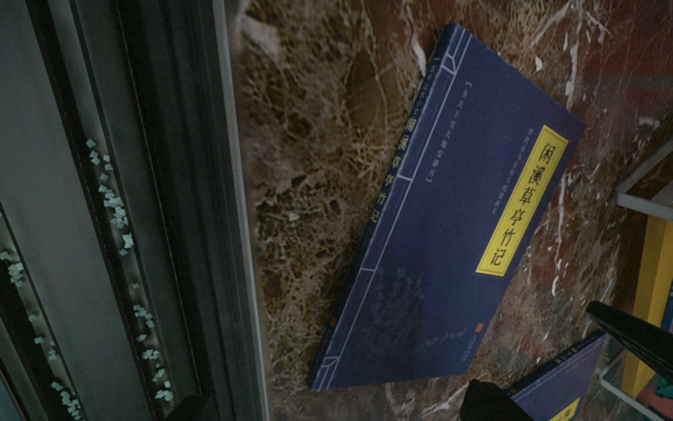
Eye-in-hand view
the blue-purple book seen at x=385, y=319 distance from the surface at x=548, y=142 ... 138 mm
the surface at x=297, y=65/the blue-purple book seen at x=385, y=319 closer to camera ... the surface at x=297, y=65
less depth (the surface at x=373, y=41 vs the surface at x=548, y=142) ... the surface at x=373, y=41
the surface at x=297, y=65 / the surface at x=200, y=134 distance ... 52 mm
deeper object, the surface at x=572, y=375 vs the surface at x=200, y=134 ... the surface at x=572, y=375
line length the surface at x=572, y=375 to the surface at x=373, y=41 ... 397 mm
